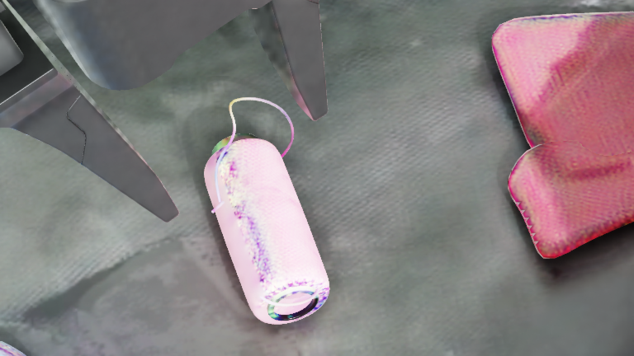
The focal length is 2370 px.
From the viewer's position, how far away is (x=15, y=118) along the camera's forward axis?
1.653 feet

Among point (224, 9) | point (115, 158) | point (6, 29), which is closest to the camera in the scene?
point (224, 9)

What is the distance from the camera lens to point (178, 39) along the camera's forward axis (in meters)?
0.444

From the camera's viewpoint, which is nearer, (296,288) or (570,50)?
(296,288)

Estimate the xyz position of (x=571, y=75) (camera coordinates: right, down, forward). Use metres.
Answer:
(0.065, -0.026, 0.608)

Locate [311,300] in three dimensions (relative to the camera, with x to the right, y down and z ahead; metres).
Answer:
(-0.001, 0.029, 0.566)

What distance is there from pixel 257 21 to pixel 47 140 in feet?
0.204

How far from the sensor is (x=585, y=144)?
23.52 inches

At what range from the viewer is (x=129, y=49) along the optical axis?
17.25 inches

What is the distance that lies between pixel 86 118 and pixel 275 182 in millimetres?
69

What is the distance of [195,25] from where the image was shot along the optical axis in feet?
1.456

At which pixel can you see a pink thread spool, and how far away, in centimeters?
[272,281], 55.8 centimeters

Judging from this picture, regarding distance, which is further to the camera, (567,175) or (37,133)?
(567,175)

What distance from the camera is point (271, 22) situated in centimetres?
53.7

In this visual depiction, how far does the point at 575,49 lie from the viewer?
2.010ft

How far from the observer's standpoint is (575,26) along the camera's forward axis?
0.618 m

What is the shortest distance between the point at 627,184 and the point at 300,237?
8.6 centimetres

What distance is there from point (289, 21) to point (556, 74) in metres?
0.101
